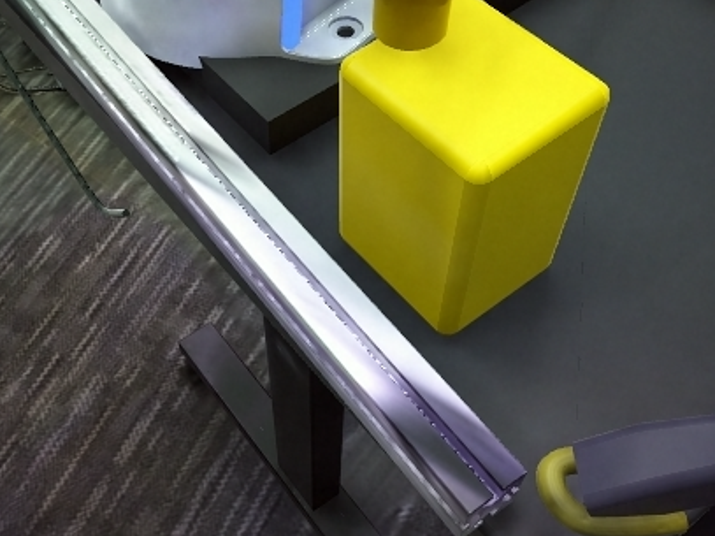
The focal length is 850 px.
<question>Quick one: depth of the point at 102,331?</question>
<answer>131 cm.</answer>
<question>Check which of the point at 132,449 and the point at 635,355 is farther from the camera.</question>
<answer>The point at 132,449.</answer>
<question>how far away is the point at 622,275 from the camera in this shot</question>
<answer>37 cm.</answer>
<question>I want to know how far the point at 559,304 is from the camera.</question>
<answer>36 cm.</answer>
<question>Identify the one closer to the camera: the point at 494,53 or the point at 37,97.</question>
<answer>The point at 494,53.</answer>
